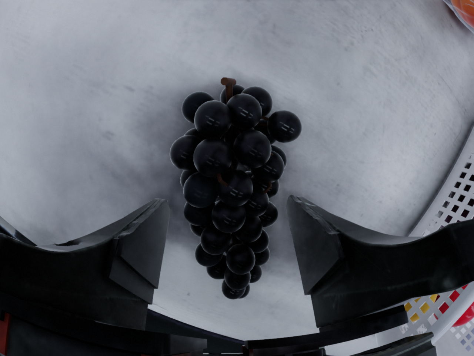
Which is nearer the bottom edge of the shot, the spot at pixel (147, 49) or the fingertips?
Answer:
the fingertips
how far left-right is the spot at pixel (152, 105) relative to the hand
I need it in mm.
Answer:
left by 47mm
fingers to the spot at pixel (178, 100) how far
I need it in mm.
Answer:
67mm
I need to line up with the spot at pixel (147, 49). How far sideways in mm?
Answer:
left by 49mm
